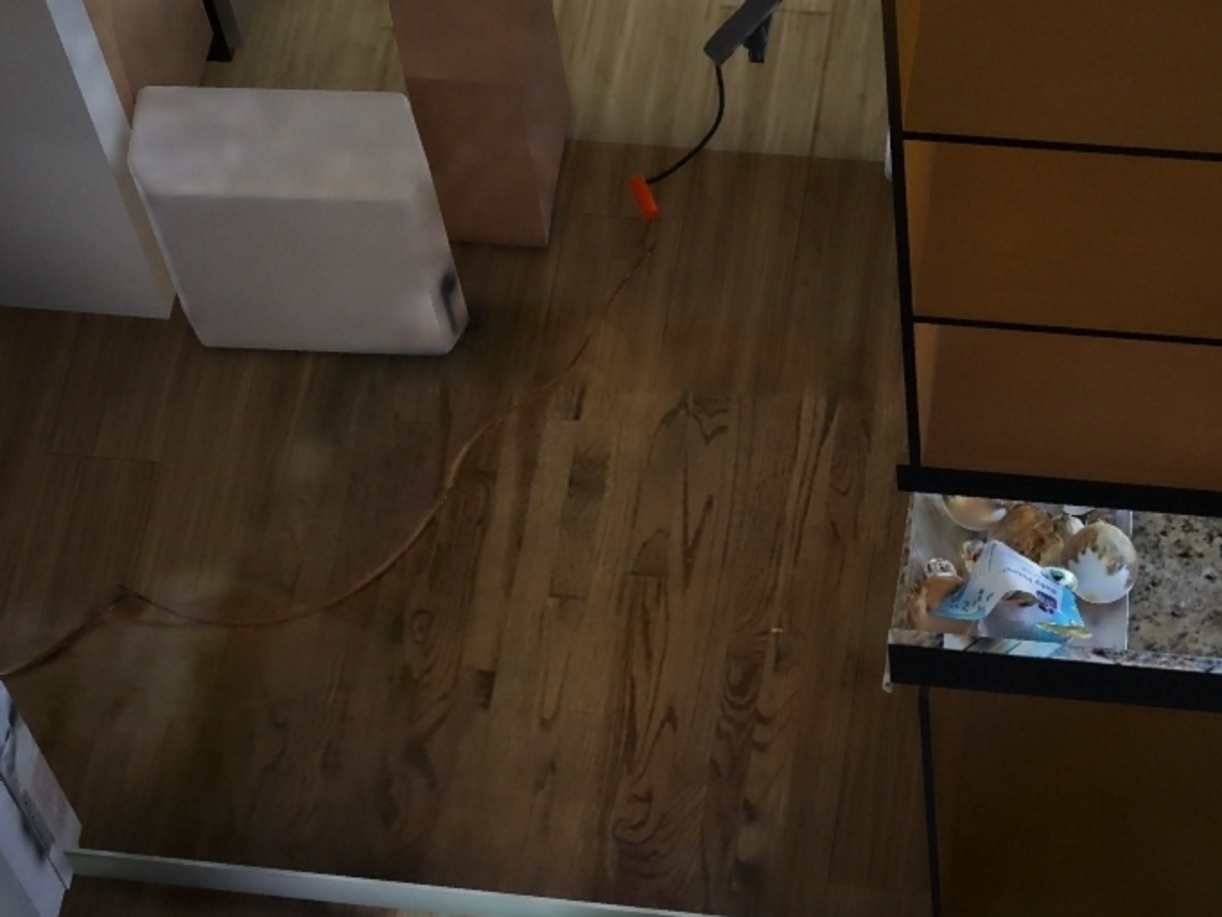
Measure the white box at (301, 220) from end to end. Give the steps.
Real size ≈ 44.9 cm
Endpoints: (147, 216), (442, 224)
Size in pixels = sqrt((442 - 147)^2 + (224 - 216)^2) = 295 px
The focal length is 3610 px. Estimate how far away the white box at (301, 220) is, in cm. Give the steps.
Distance = focal length * real size / size in pixels = 3610 * 44.9 / 295 = 549.5 cm
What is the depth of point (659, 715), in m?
5.418
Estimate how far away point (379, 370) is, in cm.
576.3
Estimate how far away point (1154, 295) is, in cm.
365.0
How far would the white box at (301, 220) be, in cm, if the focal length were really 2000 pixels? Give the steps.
Distance = focal length * real size / size in pixels = 2000 * 44.9 / 295 = 304.4 cm
